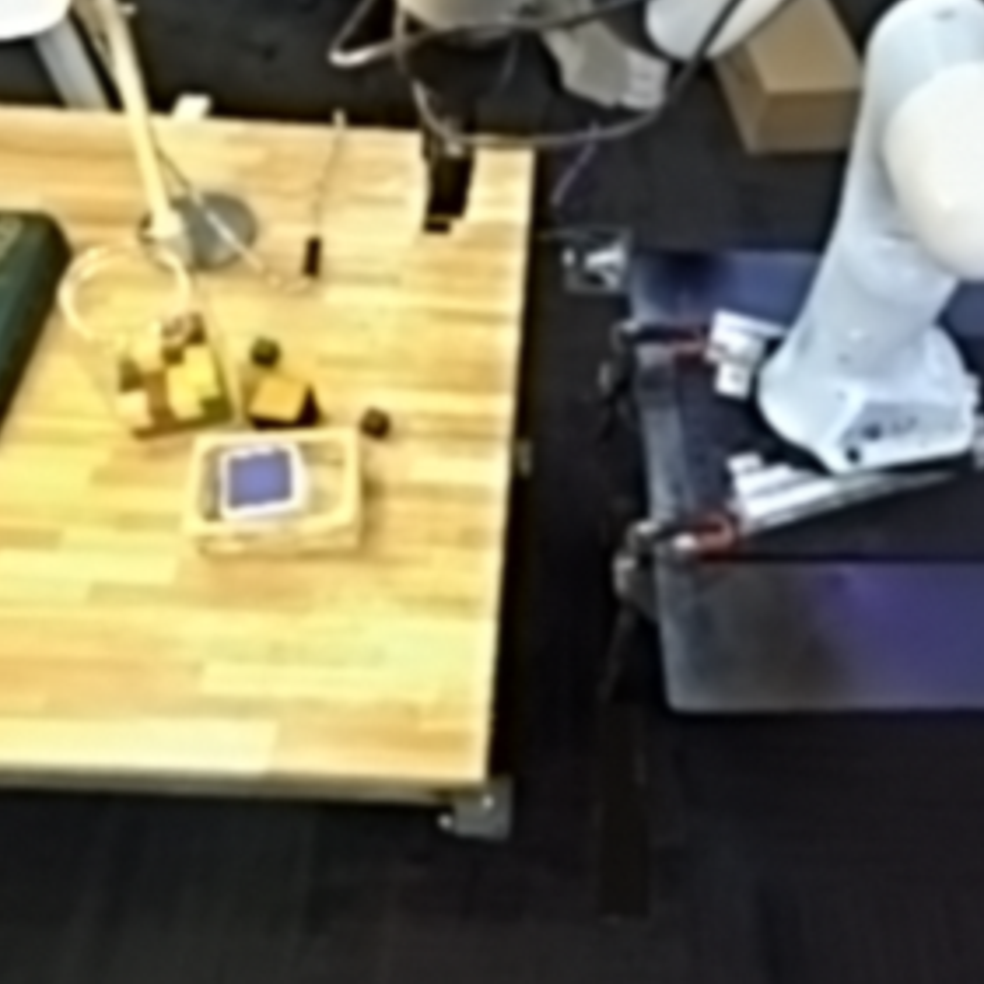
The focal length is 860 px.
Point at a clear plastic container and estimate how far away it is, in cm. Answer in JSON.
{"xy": [152, 372], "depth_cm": 85.2}
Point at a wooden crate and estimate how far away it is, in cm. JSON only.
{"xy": [327, 502], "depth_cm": 91.6}
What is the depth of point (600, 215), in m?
2.243
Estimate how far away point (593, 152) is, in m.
2.381
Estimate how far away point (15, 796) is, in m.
1.409
